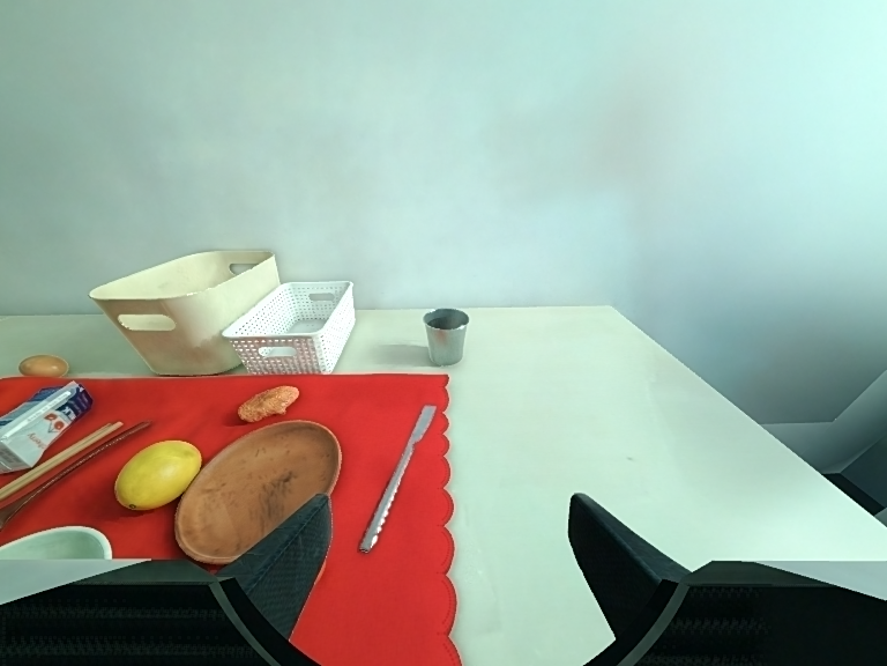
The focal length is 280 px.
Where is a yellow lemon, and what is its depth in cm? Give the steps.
Position in the image: (146, 482)
Edge pixels: (137, 454), (178, 495)
Size in pixels = sqrt((178 - 137)**2 + (495 - 454)**2) = 58 px
Actual size ~ 5.6 cm
Depth = focal length * actual size / size in pixels = 280 * 5.6 / 58 = 27.0 cm
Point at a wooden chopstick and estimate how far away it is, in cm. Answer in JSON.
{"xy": [50, 465], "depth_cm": 31.6}
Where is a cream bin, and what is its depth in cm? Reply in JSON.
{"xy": [191, 327], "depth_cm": 41.3}
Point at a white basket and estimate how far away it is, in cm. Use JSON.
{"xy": [302, 347], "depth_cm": 42.1}
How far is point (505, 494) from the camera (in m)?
0.297
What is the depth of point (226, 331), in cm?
41.5
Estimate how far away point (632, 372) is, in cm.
46.8
